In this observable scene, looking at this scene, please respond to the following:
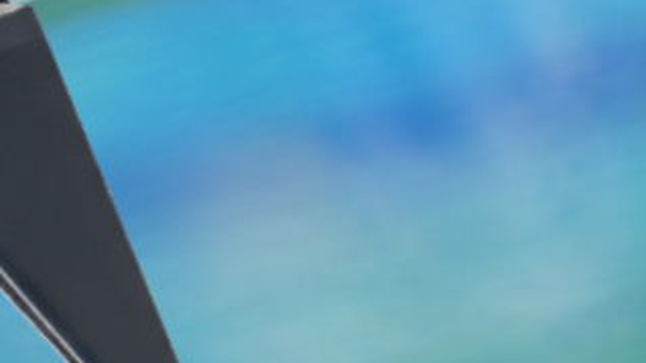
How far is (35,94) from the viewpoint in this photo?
1.547 feet

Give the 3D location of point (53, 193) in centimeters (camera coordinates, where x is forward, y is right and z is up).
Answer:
(47.6, -2.8, -0.1)

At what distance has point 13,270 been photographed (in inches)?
18.82

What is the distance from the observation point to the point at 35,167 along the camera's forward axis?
474mm

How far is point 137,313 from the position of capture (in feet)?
1.59

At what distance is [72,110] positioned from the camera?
0.47 meters

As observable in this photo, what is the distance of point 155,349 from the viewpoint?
485mm

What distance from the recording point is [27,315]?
1.692ft

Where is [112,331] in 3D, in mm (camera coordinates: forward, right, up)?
(483, -22, -16)

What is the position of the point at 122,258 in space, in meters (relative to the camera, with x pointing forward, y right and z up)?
(0.481, -0.021, -0.008)

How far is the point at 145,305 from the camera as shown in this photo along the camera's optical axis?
19.02 inches

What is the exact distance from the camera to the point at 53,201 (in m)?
0.48
